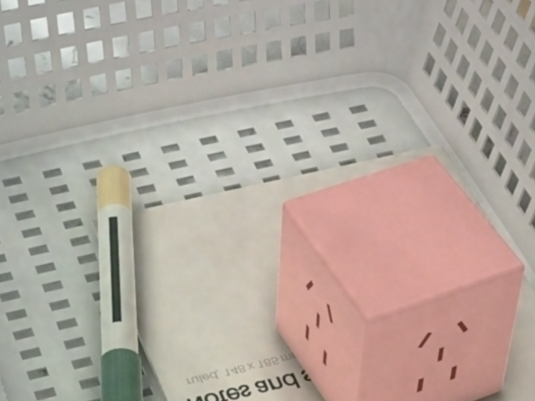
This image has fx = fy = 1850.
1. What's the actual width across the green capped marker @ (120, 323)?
Probably around 1.2 centimeters.
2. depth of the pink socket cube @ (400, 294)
Roughly 57.6 centimeters.
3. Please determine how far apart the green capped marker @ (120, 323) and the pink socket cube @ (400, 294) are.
10.7 centimeters or so.
